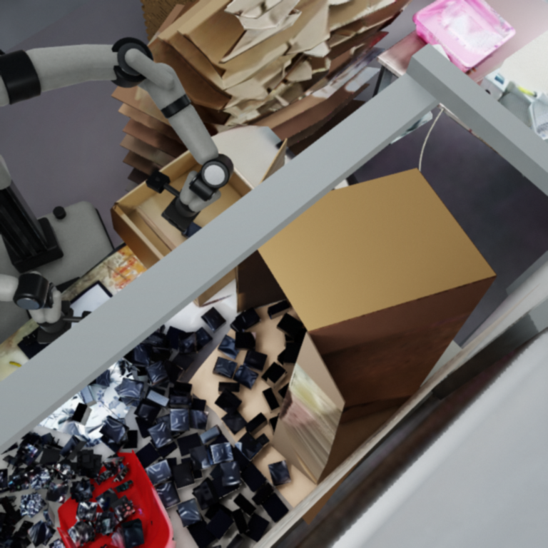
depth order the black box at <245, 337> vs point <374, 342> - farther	The black box at <245, 337>
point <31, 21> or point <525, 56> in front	Point <525, 56>
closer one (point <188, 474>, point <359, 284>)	Point <359, 284>
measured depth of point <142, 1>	2.7 metres
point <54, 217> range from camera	2.3 metres
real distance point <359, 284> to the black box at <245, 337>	0.5 metres
